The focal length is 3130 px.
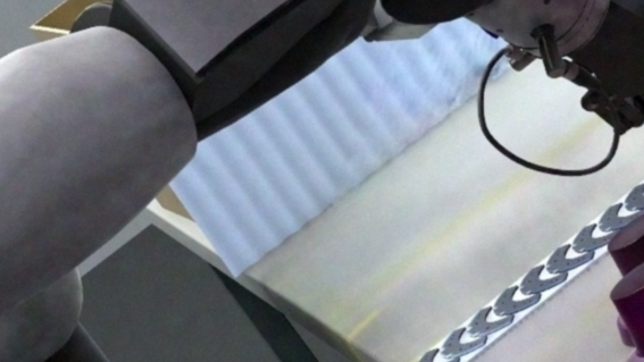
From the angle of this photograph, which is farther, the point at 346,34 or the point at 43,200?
the point at 346,34

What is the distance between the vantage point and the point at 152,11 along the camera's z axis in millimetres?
1335

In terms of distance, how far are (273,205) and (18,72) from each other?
1.031 m

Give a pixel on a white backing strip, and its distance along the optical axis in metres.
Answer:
(517,320), 1.774 metres

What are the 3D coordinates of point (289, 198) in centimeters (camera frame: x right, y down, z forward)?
(-2.5, 1.3, 234.3)

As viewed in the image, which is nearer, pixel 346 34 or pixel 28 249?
pixel 28 249

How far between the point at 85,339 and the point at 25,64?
0.473 metres

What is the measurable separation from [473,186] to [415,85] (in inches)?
9.79

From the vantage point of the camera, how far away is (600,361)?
5.325 feet

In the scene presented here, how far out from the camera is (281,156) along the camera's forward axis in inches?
92.05

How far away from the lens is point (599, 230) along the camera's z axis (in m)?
1.826

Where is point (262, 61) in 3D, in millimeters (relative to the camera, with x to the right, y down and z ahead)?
(-26, -52, 1363)

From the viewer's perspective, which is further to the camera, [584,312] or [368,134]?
[368,134]

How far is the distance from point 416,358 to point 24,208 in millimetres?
592

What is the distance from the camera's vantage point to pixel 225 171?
2.331 meters

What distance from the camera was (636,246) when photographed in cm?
159.5

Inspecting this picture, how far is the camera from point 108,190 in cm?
131.4

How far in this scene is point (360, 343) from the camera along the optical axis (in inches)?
76.85
